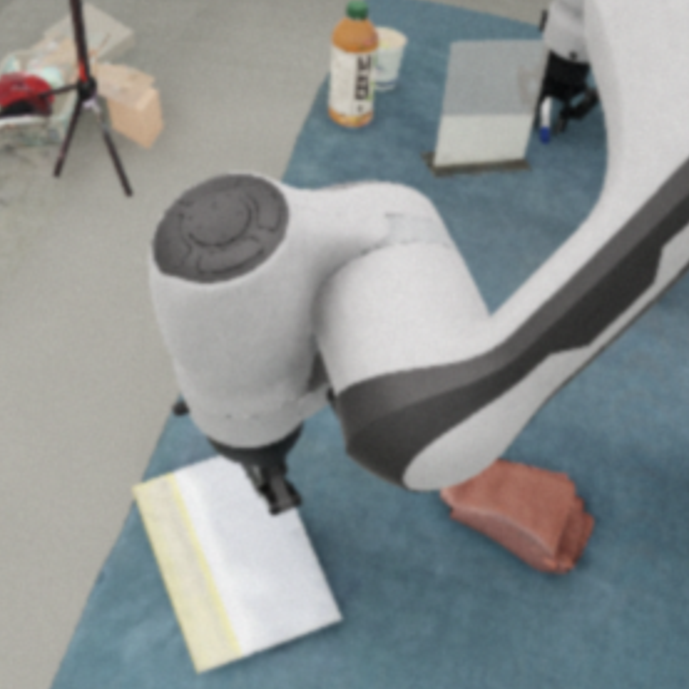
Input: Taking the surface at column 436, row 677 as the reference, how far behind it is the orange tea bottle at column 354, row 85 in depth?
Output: approximately 40.5 cm
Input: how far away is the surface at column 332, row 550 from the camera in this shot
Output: approximately 70.2 cm
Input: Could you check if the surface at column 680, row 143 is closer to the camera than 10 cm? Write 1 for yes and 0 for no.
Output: 0
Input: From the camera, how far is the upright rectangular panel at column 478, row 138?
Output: approximately 103.7 cm
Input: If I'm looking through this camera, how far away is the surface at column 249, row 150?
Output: approximately 220.7 cm
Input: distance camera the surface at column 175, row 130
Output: approximately 225.3 cm
